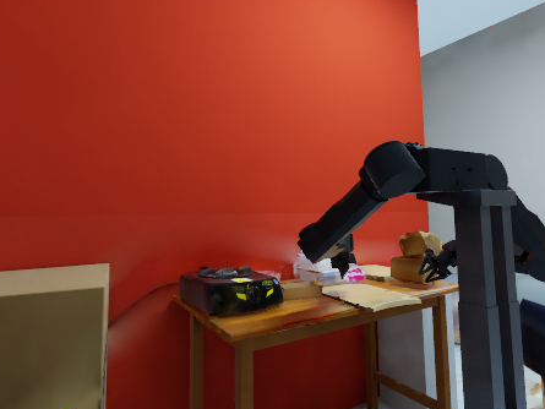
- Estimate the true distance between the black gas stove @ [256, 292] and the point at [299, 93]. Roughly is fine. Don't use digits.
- One hundred twenty centimetres.
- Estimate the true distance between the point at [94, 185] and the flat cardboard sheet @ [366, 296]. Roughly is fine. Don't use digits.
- One hundred seventeen centimetres.
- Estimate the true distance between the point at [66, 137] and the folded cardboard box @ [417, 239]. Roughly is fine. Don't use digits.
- One hundred sixty-two centimetres.
